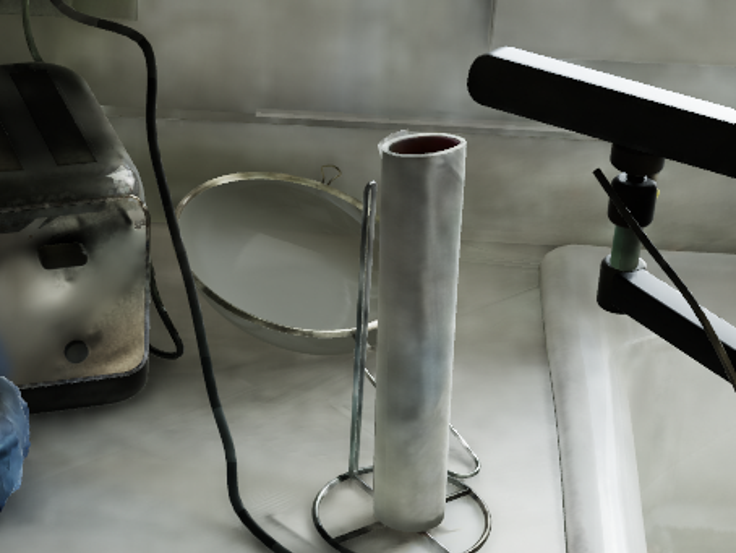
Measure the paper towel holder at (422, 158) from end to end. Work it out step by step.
Physical size ≈ 28.2 cm
Endpoints: (402, 531), (422, 133)
Size in the image = √((422 − 402)² + (531 − 133)²) = 399 px
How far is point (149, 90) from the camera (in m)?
1.87
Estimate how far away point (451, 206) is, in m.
1.63
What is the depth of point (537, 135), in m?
2.09
